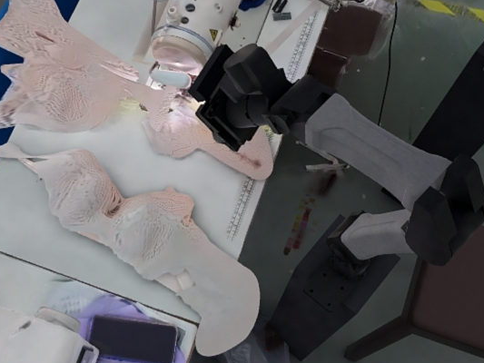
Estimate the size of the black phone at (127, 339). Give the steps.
Real span: about 16.2 cm
Endpoints: (89, 334), (175, 347)
Span in pixels = sqrt((175 - 89)^2 + (347 - 334)^2) = 87 px
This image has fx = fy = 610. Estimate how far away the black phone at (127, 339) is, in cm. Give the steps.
Distance = focal length * real span / span in pixels = 610 * 16.2 / 87 = 113.6 cm
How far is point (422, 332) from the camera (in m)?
1.451
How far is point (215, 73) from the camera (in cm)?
93.0
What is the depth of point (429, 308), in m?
1.435
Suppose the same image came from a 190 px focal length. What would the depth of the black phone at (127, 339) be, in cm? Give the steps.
Distance = focal length * real span / span in pixels = 190 * 16.2 / 87 = 35.4 cm
